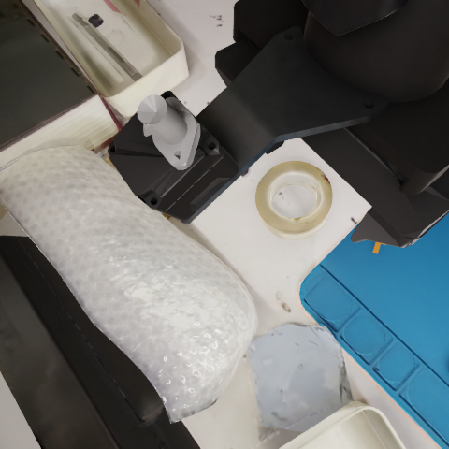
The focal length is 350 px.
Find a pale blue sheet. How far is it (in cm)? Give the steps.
Pixel: (288, 355)
Opposite edges: (254, 384), (346, 368)
Size in the image = sqrt((346 - 254)^2 + (384 - 368)^2) = 93 px
Actual size: about 7.0 cm
Distance from the camera = focal length * actual size / size in the image = 350 * 7.0 / 93 = 26.3 cm
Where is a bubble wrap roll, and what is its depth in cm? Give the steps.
Pixel: (55, 201)
Opposite edges: (77, 301), (174, 225)
Size in the image = sqrt((174 - 77)^2 + (301 - 225)^2) = 123 px
Actual size: about 9.1 cm
Distance from the camera = focal length * actual size / size in the image = 350 * 9.1 / 123 = 25.9 cm
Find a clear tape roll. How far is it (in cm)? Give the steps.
Pixel: (295, 174)
Opposite edges: (294, 160), (294, 240)
Size in the image = 240 - 160 = 80 px
Actual size: about 6.7 cm
Distance from the camera = focal length * actual size / size in the image = 350 * 6.7 / 80 = 29.3 cm
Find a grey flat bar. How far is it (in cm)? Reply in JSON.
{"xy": [121, 59], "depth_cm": 36.5}
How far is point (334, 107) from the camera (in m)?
0.11
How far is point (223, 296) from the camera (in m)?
0.24
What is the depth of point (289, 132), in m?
0.11
